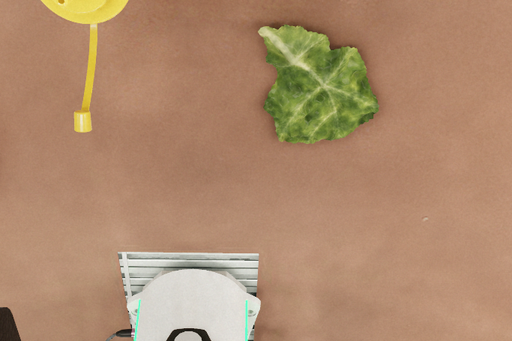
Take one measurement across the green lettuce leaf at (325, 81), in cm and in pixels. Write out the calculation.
Real size ≈ 10.2 cm
Edge pixels: (272, 85), (368, 79)
Size in the image = √((368 - 272)² + (85 - 79)²) = 96 px
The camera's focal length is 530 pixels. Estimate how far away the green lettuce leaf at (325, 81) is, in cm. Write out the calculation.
Depth = focal length · real size / size in the image = 530 · 10.2 / 96 = 56.3 cm
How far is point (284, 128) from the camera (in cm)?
59.2
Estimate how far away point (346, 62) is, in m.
0.541
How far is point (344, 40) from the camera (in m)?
0.542
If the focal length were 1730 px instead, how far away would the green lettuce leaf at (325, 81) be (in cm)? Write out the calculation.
Depth = focal length · real size / size in the image = 1730 · 10.2 / 96 = 183.8 cm
